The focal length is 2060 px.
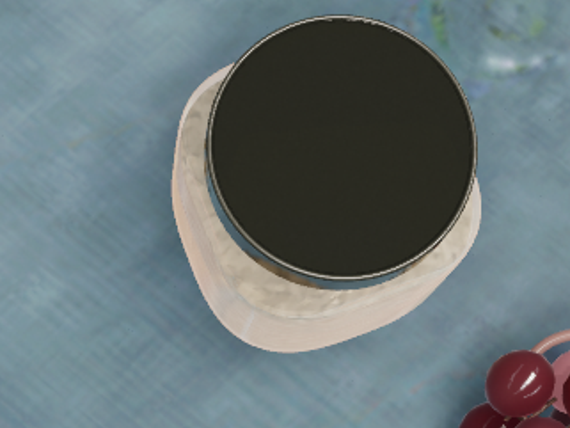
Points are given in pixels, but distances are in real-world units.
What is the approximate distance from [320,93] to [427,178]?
3.3cm

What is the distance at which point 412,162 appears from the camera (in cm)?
49.2

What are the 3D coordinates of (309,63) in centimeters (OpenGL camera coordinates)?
(0.6, 3.6, -49.4)

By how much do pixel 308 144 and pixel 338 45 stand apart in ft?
0.084

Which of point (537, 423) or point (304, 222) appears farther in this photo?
point (537, 423)

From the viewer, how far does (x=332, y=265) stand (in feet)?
1.592

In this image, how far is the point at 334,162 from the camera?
0.490 m

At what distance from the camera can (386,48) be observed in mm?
497

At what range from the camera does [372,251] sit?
48.7 cm

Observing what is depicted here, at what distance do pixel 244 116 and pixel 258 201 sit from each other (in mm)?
21

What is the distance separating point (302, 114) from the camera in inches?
19.36

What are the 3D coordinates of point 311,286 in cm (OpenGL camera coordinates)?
(0.6, -1.8, -49.7)

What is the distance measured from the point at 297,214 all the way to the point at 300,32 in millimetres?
44

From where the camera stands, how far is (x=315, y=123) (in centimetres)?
49.2

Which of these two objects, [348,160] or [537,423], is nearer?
[348,160]

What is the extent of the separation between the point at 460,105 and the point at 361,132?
0.082ft

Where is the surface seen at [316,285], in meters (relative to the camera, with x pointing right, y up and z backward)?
(0.008, -0.017, -0.493)

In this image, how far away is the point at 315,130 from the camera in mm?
491

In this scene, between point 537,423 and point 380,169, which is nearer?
point 380,169

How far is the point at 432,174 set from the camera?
19.35 inches
